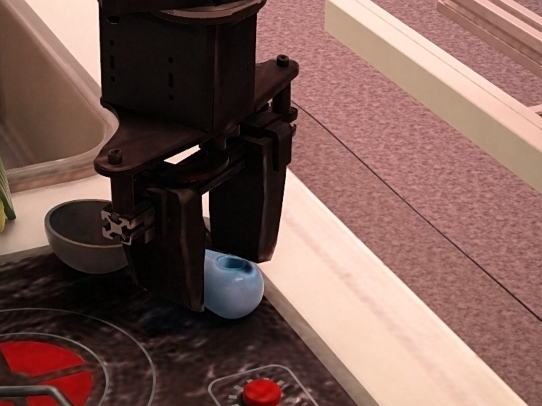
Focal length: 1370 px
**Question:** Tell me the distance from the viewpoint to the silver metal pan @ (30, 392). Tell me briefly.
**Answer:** I'd say 39.2 cm.

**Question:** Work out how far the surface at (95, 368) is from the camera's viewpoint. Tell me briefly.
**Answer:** Roughly 44.8 cm from the viewpoint.

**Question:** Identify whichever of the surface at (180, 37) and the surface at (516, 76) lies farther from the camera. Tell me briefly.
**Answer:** The surface at (516, 76) is more distant.

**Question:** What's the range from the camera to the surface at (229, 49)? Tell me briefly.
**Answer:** I'd say 43.2 cm.

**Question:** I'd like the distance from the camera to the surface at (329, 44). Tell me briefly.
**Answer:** Looks like 234.4 cm.

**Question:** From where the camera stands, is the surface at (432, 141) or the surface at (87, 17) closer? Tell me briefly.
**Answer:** The closer one is the surface at (87, 17).

